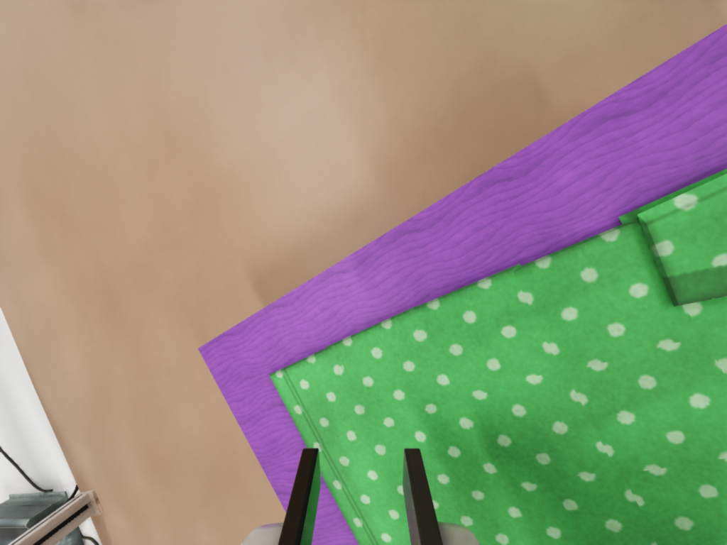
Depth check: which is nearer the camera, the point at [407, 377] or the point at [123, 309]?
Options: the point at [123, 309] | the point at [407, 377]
the point at [407, 377]
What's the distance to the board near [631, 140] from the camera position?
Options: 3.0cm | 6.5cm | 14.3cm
14.3cm
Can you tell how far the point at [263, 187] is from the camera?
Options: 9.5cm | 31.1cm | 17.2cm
31.1cm
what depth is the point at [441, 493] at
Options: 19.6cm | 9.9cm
19.6cm
